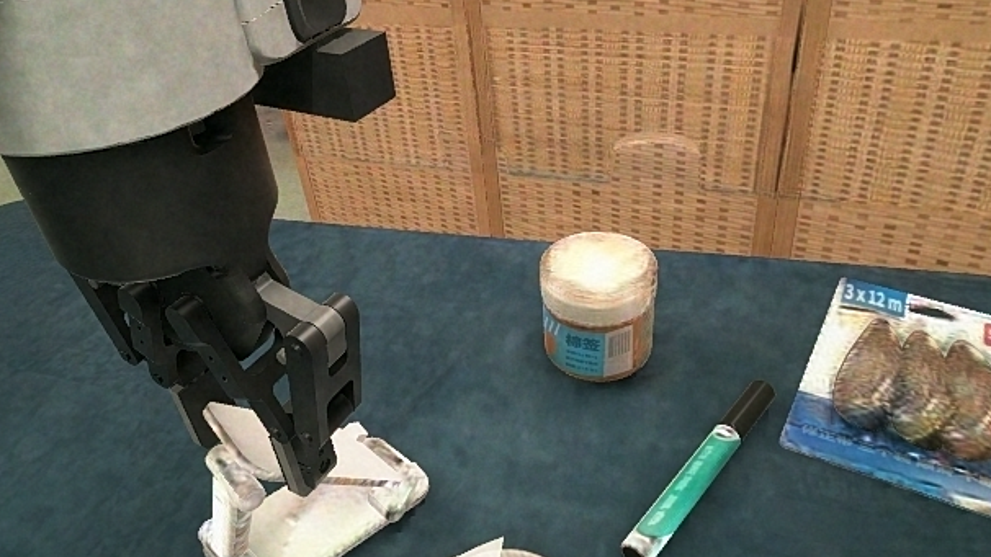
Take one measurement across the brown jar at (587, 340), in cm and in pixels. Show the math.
Physical size ≈ 7.0 cm
Endpoints: (544, 340), (652, 341)
Apparent size = √((652 - 544)² + (341 - 340)²) = 108 px
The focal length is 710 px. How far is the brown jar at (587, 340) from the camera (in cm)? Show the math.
Depth = focal length × physical size / apparent size = 710 × 7.0 / 108 = 46.0 cm
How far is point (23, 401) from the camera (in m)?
0.491
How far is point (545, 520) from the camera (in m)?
0.381
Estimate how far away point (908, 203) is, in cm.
93.4
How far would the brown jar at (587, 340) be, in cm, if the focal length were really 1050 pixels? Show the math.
Depth = focal length × physical size / apparent size = 1050 × 7.0 / 108 = 68.1 cm
